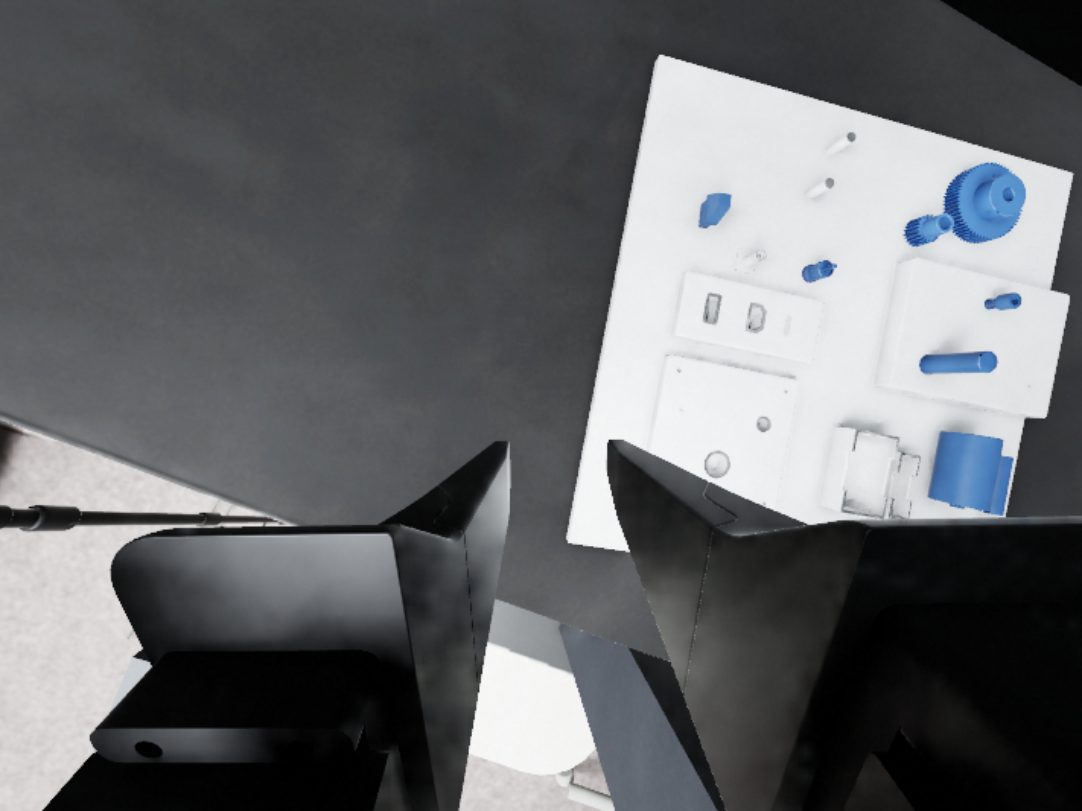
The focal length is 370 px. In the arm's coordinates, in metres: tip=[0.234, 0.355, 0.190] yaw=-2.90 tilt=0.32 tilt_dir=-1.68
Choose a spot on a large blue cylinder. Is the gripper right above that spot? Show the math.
Large blue cylinder: at (950, 480)
Going straight down, the gripper lands at: (511, 410)
Gap right in the picture ≈ 0.349 m
Gap up in the picture ≈ -0.062 m
Picture right, in the arm's axes = (cos(yaw), sin(yaw)) = (cos(-2.90), sin(-2.90)) = (-0.971, -0.239)
Picture up, in the arm's axes = (-sin(yaw), cos(yaw)) = (0.239, -0.971)
Move = gap right × picture right + gap up × picture up = 0.349 × (-0.971, -0.239) + (-0.062) × (0.239, -0.971) = (-0.354, -0.023) m
New position = tip + move = (0.234, 0.355) + (-0.354, -0.023) = (-0.120, 0.332) m
Length of the move = √((-0.354)² + (-0.023)²) = 0.355 m
Lined up (within 0.02 m)? 0.355 ≥ 0.02, so no
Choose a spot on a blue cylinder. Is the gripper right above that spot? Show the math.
Blue cylinder: at (942, 361)
Going straight down, the gripper lands at: (511, 410)
Gap right in the picture ≈ 0.329 m
Gap up in the picture ≈ 0.032 m
Picture right, in the arm's axes = (cos(yaw), sin(yaw)) = (cos(-2.90), sin(-2.90)) = (-0.971, -0.239)
Picture up, in the arm's axes = (-sin(yaw), cos(yaw)) = (0.239, -0.971)
Move = gap right × picture right + gap up × picture up = 0.329 × (-0.971, -0.239) + 0.032 × (0.239, -0.971) = (-0.312, -0.110) m
New position = tip + move = (0.234, 0.355) + (-0.312, -0.110) = (-0.078, 0.245) m
Length of the move = √((-0.312)² + (-0.110)²) = 0.331 m
Lined up (within 0.02 m)? 0.331 ≥ 0.02, so no
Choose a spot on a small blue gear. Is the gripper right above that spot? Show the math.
Small blue gear: at (924, 235)
Going straight down, the gripper lands at: (511, 410)
Gap right in the picture ≈ 0.335 m
Gap up in the picture ≈ 0.135 m
Picture right, in the arm's axes = (cos(yaw), sin(yaw)) = (cos(-2.90), sin(-2.90)) = (-0.971, -0.239)
Picture up, in the arm's axes = (-sin(yaw), cos(yaw)) = (0.239, -0.971)
Move = gap right × picture right + gap up × picture up = 0.335 × (-0.971, -0.239) + 0.135 × (0.239, -0.971) = (-0.293, -0.211) m
New position = tip + move = (0.234, 0.355) + (-0.293, -0.211) = (-0.059, 0.144) m
Length of the move = √((-0.293)² + (-0.211)²) = 0.361 m
Lined up (within 0.02 m)? 0.361 ≥ 0.02, so no
